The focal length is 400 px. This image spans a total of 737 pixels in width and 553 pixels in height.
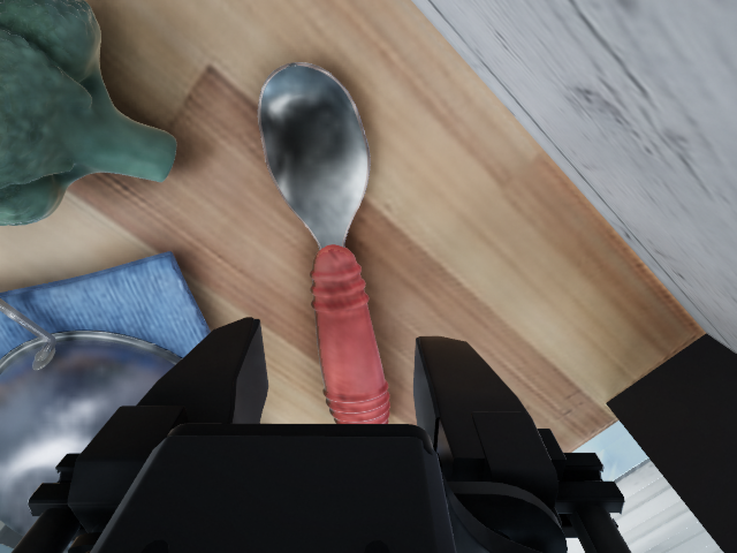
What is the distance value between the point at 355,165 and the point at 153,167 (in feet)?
0.18

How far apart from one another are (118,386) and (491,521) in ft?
0.40

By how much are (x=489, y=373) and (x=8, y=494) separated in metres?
0.15

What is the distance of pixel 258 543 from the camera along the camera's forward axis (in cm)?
3.0

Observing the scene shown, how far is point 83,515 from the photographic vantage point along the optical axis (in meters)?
0.06

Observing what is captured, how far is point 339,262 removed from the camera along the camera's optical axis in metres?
0.13

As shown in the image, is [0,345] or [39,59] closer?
[39,59]

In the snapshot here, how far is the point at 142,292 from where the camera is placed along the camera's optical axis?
0.13 meters

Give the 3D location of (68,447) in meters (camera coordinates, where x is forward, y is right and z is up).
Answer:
(0.121, -0.090, -0.051)

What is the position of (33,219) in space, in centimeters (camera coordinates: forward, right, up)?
(10.0, -8.3, 1.4)

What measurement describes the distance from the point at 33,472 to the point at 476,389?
13.5cm

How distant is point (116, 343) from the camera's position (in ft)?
0.45

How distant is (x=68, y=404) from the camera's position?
123 millimetres

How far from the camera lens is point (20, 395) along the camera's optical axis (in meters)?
0.12

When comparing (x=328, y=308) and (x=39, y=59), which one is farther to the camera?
(x=328, y=308)

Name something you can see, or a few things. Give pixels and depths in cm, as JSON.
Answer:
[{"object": "spoon", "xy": [311, 119], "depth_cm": 11.6}]

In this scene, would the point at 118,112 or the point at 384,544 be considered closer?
the point at 384,544

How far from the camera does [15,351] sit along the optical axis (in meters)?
0.14
